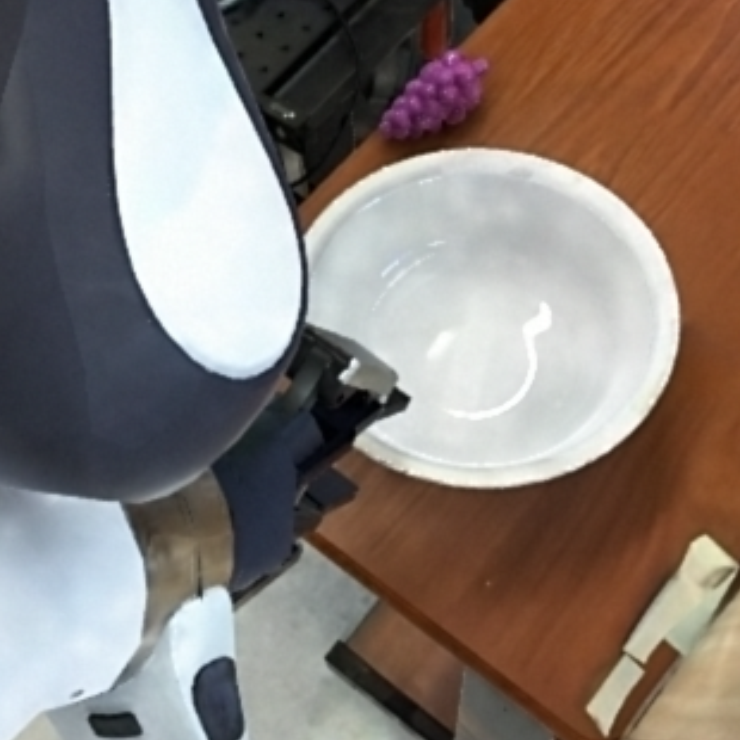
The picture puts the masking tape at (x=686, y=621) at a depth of 54.3cm.
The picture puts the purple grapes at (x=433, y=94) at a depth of 67.8cm.
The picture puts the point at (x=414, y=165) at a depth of 60.5cm.
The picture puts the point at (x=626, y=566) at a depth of 56.0cm.
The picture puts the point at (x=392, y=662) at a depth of 122.5cm.
